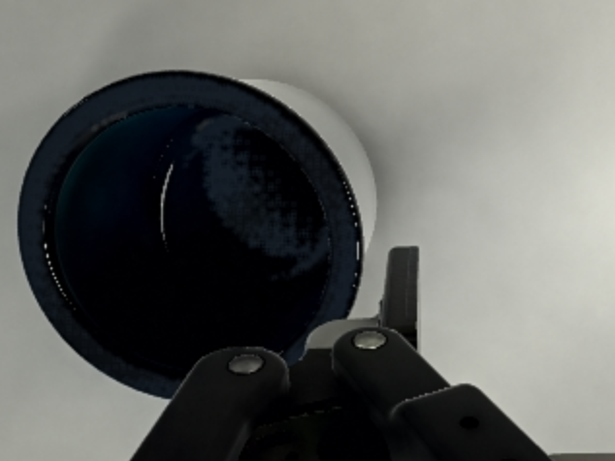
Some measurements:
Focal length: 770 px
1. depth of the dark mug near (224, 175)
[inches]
12.4 inches
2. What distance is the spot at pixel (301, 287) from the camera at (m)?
0.316 meters
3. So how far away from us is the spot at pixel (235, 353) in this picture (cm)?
11.9 centimeters
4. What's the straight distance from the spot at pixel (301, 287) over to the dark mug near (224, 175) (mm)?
54 millimeters
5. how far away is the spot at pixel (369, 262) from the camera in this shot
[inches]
12.8 inches
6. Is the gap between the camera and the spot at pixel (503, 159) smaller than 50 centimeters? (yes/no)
Yes
